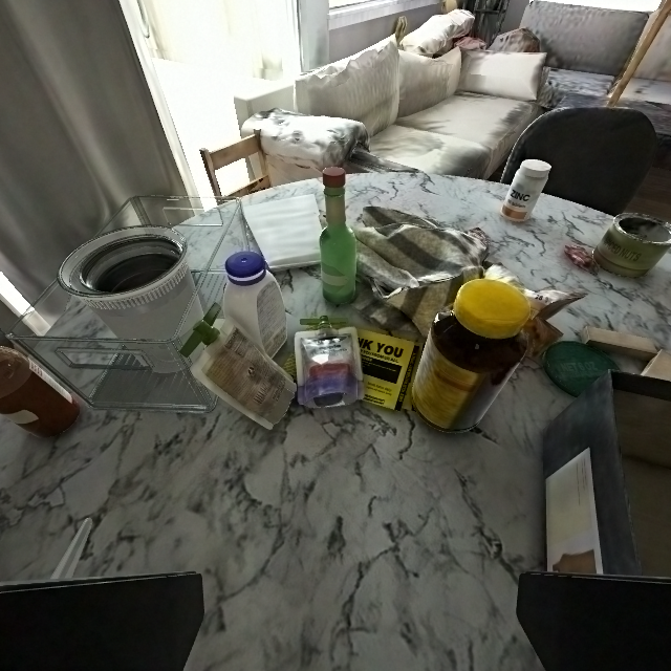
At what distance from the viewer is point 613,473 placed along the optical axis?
228 millimetres

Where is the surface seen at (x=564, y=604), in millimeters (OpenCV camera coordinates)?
(42, 50, 63)

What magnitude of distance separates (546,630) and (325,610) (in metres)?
0.259

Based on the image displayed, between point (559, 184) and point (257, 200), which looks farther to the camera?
point (559, 184)

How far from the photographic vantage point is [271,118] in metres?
1.373

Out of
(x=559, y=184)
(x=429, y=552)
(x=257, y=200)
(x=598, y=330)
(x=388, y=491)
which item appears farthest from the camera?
(x=559, y=184)

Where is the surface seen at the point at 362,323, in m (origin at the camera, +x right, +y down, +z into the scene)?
(0.037, -0.017, 0.469)

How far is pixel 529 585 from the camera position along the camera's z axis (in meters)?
0.074

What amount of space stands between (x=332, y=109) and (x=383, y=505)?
1736mm

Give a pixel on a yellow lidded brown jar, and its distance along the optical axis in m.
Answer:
(468, 361), 0.271 m

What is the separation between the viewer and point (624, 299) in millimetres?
499

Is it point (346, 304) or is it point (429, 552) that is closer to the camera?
point (429, 552)

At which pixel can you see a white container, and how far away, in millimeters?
[161, 295], 326 millimeters

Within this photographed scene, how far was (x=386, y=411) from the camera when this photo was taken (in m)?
0.380

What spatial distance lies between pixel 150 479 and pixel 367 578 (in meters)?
0.223

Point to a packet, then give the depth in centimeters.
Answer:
(331, 368), 38.4 centimeters

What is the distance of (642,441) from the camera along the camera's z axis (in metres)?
0.324

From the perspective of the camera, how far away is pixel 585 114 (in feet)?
3.041

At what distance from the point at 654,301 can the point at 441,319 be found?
1.402 feet

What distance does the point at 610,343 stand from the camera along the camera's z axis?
1.391ft

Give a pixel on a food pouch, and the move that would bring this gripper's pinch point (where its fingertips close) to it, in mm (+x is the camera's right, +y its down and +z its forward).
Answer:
(257, 390), offset (-84, -5, 259)
